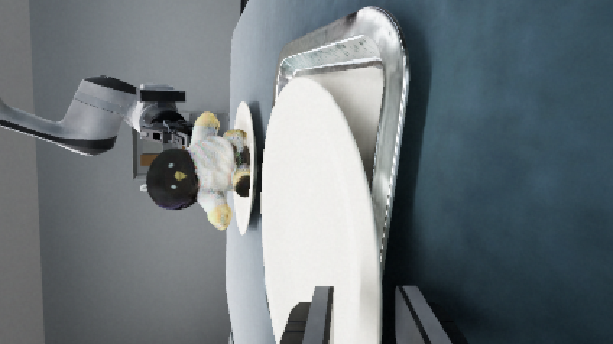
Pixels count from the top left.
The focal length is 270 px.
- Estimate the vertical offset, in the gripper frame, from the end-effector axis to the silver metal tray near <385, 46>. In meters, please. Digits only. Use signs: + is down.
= -0.099
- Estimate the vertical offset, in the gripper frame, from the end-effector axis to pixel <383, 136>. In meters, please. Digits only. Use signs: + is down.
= -0.063
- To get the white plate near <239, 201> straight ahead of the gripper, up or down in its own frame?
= down
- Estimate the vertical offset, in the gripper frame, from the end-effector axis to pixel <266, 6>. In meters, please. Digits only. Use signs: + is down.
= -0.244
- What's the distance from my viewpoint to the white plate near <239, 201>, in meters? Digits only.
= 0.481
